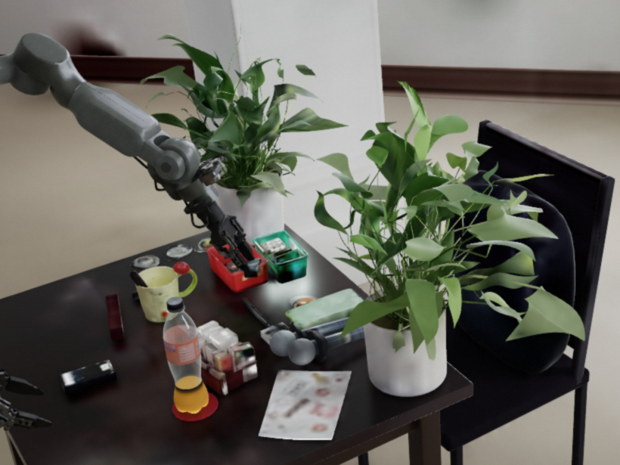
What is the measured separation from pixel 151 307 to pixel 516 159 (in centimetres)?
93.9

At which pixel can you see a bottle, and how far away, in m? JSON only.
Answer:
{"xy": [178, 331], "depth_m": 1.938}

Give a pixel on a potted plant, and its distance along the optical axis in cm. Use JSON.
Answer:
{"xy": [387, 320], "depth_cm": 200.2}

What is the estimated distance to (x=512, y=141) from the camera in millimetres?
2543

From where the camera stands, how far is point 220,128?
2454 mm

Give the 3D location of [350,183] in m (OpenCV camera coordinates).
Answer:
(0.070, -0.085, 1.830)

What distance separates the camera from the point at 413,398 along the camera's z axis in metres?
2.02

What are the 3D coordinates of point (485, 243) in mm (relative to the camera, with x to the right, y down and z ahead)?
(287, 17, 1726)

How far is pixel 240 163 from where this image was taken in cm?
248.9

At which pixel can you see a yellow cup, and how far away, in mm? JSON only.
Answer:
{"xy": [161, 292], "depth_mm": 2289}

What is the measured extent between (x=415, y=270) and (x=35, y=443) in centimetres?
78.8

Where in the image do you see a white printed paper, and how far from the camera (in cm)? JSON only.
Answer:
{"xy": [305, 397], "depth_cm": 204.5}

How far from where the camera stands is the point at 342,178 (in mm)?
1813

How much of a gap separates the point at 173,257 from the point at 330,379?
65.9 centimetres

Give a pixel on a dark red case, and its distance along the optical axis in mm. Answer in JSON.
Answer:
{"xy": [117, 323], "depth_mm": 2289}

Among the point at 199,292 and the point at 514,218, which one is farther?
the point at 199,292

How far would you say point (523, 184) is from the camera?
2537mm

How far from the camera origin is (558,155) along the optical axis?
242.3 cm

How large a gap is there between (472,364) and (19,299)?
109.3cm

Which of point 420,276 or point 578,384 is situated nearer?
point 420,276

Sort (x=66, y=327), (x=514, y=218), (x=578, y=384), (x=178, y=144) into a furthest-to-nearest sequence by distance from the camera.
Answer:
(x=578, y=384)
(x=66, y=327)
(x=178, y=144)
(x=514, y=218)

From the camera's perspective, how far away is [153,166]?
220.2 cm
